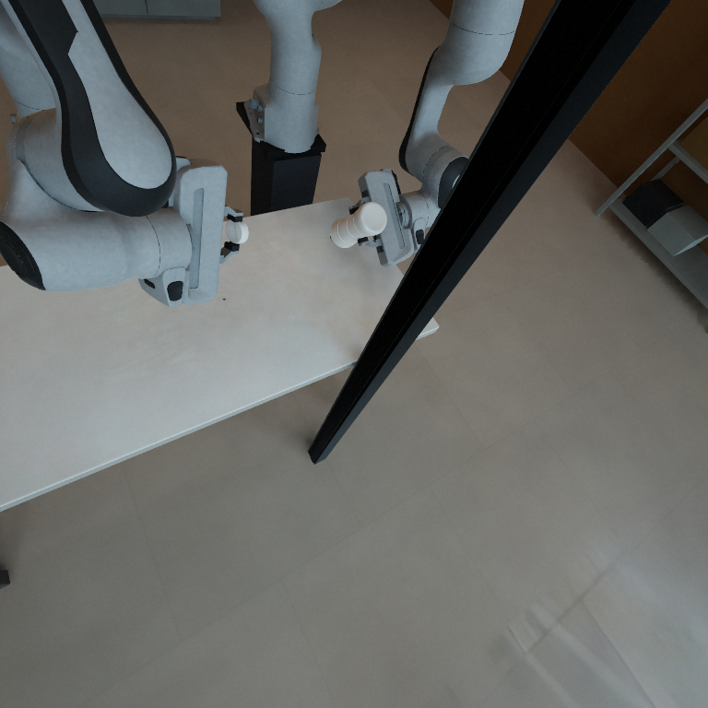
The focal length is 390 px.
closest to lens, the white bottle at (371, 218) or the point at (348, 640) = The white bottle at (371, 218)
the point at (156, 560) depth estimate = 1.175 m
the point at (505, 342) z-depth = 1.913 m
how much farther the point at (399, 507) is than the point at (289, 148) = 0.407 m
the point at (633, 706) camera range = 1.302 m
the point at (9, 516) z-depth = 1.139 m
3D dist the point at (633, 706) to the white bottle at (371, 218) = 1.763 m
